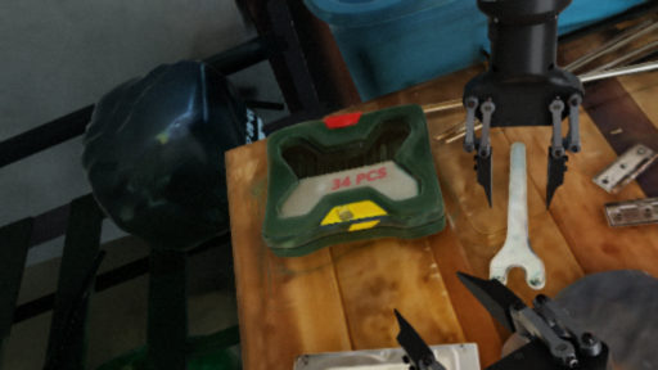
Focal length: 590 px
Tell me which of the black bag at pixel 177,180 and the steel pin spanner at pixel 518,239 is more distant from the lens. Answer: The black bag.
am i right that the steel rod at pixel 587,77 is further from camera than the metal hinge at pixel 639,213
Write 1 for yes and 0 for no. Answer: 1
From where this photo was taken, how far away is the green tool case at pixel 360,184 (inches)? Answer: Roughly 22.8 in.
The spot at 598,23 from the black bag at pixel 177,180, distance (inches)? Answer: Roughly 27.4 in.
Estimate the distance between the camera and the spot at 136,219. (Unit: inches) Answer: Roughly 42.3 in.
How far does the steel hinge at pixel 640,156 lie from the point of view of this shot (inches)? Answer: Roughly 22.0 in.
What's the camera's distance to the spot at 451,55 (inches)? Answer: Roughly 27.3 in.
